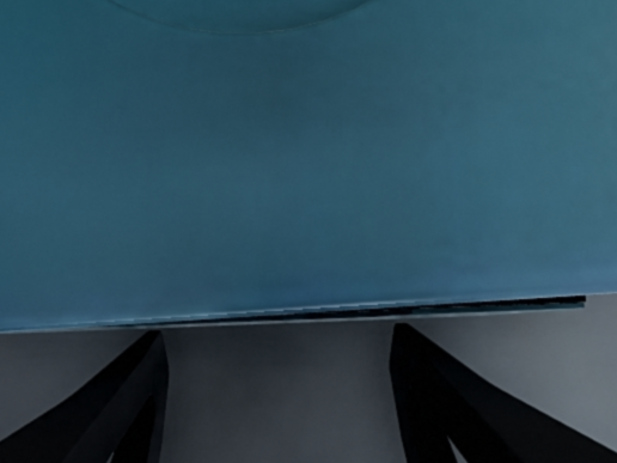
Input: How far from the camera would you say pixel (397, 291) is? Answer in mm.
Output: Looks like 70 millimeters.
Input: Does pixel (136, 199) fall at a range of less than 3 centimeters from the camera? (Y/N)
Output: N.
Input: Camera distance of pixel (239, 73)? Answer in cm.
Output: 7.3 centimeters from the camera.
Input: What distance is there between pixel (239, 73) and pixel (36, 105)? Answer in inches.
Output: About 1.2 inches.
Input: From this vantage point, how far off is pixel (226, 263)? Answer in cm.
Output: 6.8 centimeters from the camera.
